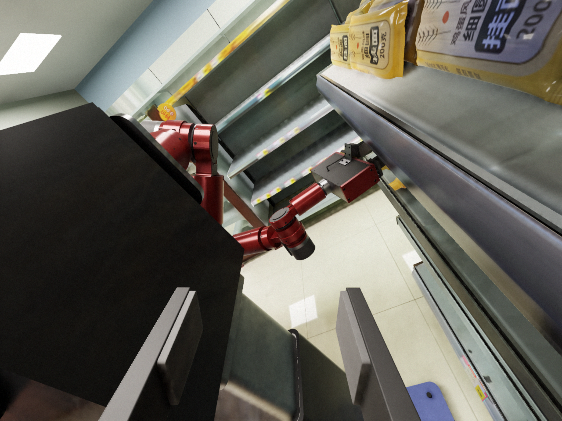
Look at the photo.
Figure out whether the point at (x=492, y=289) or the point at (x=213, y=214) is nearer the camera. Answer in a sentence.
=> Comparing how far the point at (x=213, y=214) and the point at (x=492, y=289) are from the camera, the nearer is the point at (x=492, y=289).
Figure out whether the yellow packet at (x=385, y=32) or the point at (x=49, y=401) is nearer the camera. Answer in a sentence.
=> Comparing how far the point at (x=49, y=401) and the yellow packet at (x=385, y=32) are from the camera, the nearer is the point at (x=49, y=401).
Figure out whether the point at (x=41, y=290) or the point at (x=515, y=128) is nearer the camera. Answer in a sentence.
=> Comparing how far the point at (x=515, y=128) and the point at (x=41, y=290) are from the camera, the nearer is the point at (x=515, y=128).
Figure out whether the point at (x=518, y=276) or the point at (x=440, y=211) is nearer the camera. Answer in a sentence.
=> Comparing how far the point at (x=440, y=211) and the point at (x=518, y=276) are from the camera, the nearer is the point at (x=518, y=276).
